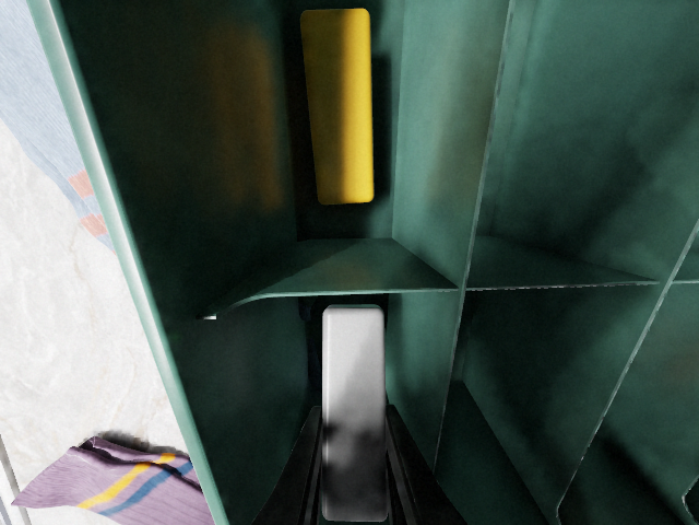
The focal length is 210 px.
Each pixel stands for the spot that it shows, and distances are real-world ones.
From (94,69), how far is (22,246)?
178mm

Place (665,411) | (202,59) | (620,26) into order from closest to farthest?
(202,59) → (620,26) → (665,411)

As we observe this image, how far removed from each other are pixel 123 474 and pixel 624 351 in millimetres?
304

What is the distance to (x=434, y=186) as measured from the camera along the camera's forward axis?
0.066 metres

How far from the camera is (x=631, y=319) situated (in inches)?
2.49

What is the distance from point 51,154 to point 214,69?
0.120m

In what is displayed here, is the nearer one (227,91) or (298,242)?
(227,91)

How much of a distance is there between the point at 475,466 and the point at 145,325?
156 mm

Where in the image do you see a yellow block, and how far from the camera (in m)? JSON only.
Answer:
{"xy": [348, 159], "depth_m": 0.085}

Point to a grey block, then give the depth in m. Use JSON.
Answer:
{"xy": [354, 340], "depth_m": 0.077}

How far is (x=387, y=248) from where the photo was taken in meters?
0.094

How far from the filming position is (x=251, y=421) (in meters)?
0.064

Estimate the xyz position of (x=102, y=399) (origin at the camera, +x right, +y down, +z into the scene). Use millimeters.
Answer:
(-180, 100, 151)

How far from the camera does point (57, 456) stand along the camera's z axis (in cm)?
16.7

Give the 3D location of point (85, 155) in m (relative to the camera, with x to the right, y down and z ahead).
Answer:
(-0.034, -0.014, 0.027)

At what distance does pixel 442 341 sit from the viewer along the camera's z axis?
0.209 ft

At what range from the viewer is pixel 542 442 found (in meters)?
0.093

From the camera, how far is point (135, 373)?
0.146 m

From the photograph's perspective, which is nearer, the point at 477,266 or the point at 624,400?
the point at 477,266
